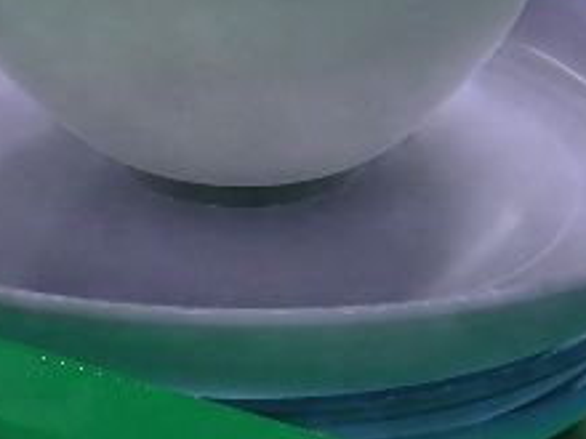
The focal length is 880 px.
> How far off is the spot at pixel (491, 19) from whoever took this picture?
144 mm
> Okay, the spot at pixel (448, 35) versus the spot at pixel (563, 89): which one's closer to the camera?
The spot at pixel (448, 35)
> Determine the distance from the spot at pixel (366, 206) to the spot at pixel (33, 166).
70 mm
